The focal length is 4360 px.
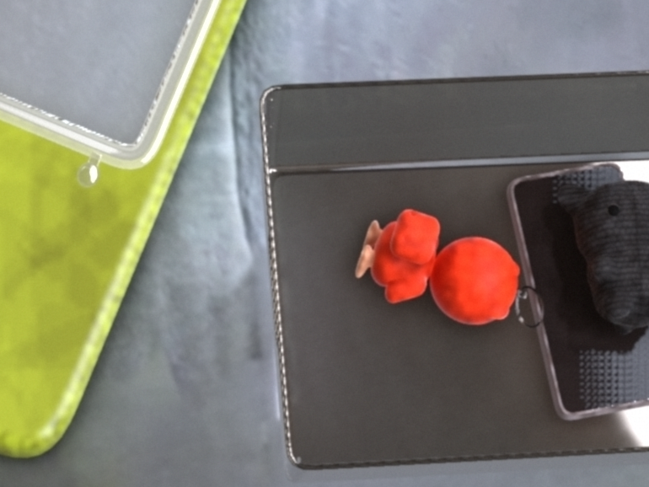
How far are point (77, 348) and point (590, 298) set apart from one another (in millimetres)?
288

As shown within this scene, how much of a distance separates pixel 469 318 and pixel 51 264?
23.0cm

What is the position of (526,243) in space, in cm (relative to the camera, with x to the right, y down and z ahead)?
(11.2, 0.0, 242.2)

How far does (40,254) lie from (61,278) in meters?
0.02

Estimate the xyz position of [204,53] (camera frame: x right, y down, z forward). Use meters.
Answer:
(-0.066, -0.105, 2.408)

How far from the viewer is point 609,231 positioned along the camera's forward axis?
7.807 ft

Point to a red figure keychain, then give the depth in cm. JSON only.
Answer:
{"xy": [460, 289], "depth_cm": 237.9}

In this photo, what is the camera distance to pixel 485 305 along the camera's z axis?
93.75 inches

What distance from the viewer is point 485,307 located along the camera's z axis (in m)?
2.38

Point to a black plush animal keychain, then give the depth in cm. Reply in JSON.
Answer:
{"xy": [634, 265], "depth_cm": 237.3}

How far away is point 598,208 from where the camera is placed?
7.829ft

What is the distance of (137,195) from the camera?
2386 millimetres

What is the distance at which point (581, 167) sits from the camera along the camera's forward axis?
7.999 feet

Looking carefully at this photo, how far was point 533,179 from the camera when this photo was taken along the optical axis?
2.43 meters

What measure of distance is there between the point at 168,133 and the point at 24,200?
0.09m

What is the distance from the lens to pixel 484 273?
2379 mm
